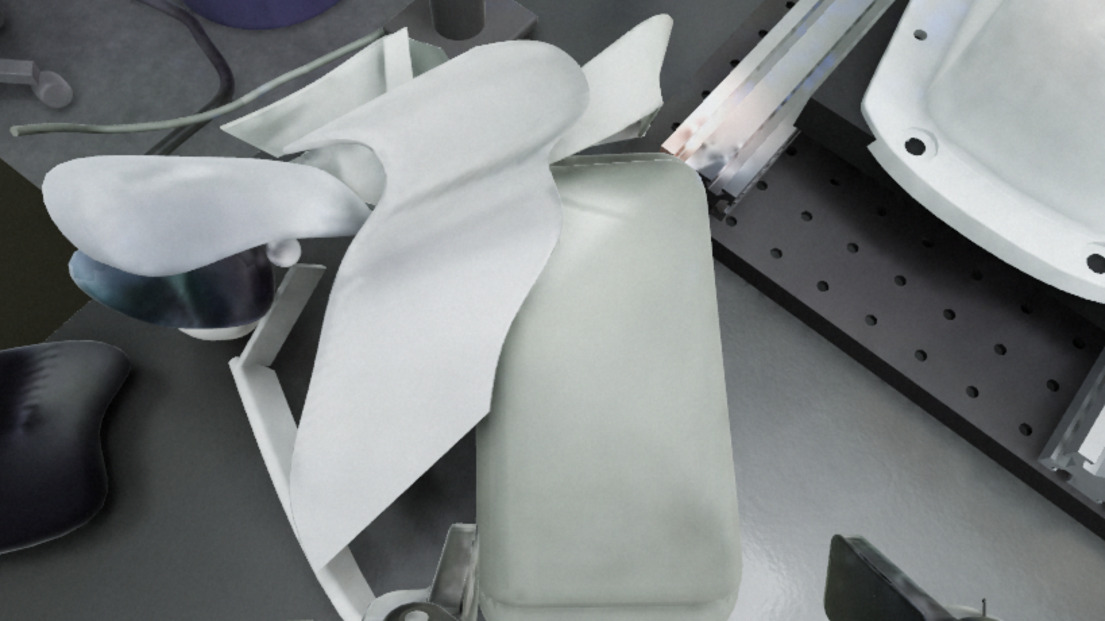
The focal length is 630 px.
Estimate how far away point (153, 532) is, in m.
0.257
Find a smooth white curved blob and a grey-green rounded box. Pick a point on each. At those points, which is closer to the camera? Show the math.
Smooth white curved blob: pixel (142, 240), depth ≈ 15.6 cm
Grey-green rounded box: pixel (594, 320), depth ≈ 20.0 cm
Compare the depths: 15.6 < 20.0
Answer: smooth white curved blob
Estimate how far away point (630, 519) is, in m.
0.185
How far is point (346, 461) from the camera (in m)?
0.183
